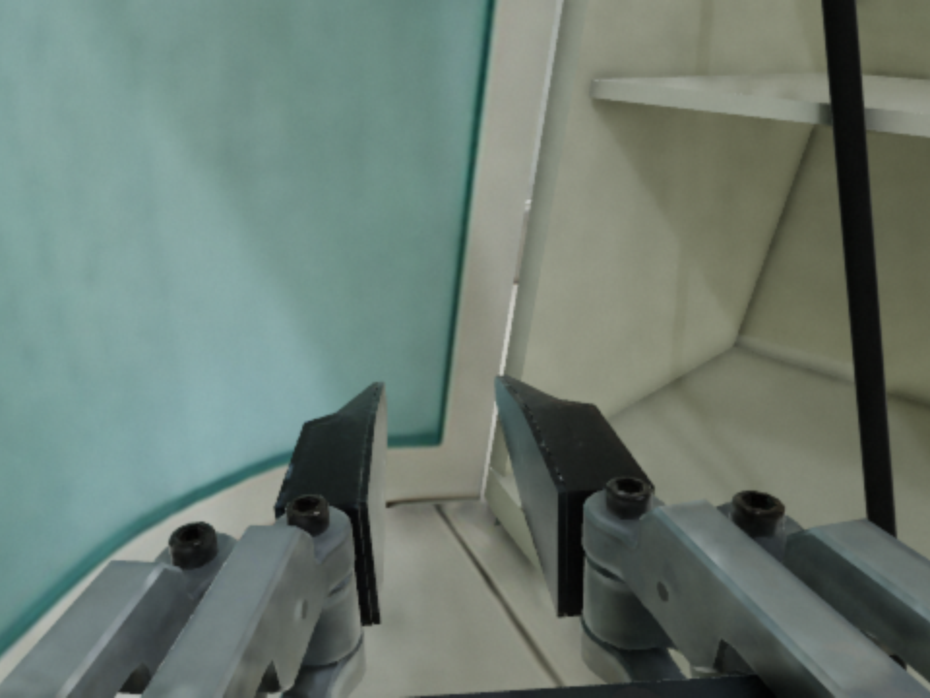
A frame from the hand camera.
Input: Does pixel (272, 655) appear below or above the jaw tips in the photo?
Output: below
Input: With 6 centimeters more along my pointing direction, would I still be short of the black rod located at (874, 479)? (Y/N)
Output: Y
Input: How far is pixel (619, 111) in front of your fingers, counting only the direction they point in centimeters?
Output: 21.6
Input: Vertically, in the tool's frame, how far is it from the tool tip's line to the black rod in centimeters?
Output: down: 8.9
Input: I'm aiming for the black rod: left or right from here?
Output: right
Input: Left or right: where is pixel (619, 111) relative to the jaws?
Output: right
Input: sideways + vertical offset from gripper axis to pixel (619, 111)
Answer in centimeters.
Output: right: 10.5, up: 6.8
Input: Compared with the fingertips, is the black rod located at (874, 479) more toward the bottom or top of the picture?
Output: bottom
